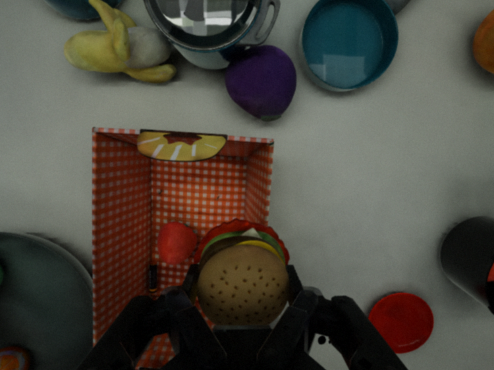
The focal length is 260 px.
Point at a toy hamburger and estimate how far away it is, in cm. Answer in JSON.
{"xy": [236, 253], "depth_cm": 17.6}
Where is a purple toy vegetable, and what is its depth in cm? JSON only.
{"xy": [258, 68], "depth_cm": 27.2}
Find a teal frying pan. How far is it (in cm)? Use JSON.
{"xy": [338, 28], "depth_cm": 32.4}
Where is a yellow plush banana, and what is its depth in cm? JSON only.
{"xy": [139, 47], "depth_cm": 28.2}
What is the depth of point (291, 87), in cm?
29.0
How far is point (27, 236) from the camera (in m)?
0.332
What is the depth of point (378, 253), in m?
0.369
